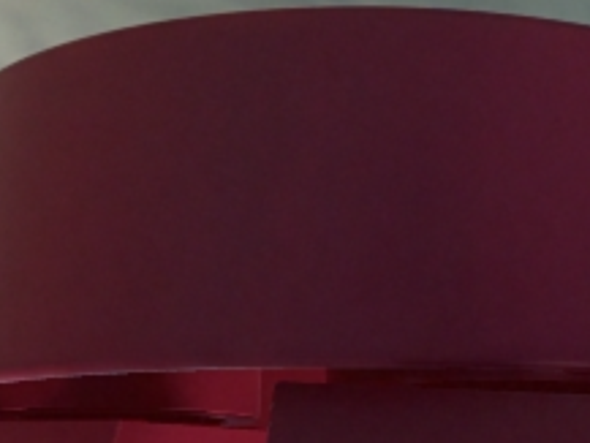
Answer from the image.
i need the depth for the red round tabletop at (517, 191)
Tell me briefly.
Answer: 3.5 inches, roughly.
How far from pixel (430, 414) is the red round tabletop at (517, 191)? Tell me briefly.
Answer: Around 0.7 inches, point to point.
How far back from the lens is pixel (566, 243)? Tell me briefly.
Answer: The depth is 3.5 inches.
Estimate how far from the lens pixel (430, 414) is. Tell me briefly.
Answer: 3.4 inches or so.
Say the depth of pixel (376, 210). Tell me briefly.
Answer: It's roughly 3.4 inches from the lens.
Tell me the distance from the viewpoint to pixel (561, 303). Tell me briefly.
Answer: That's 3.4 inches.
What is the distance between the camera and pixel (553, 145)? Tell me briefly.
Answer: Approximately 3.5 inches.
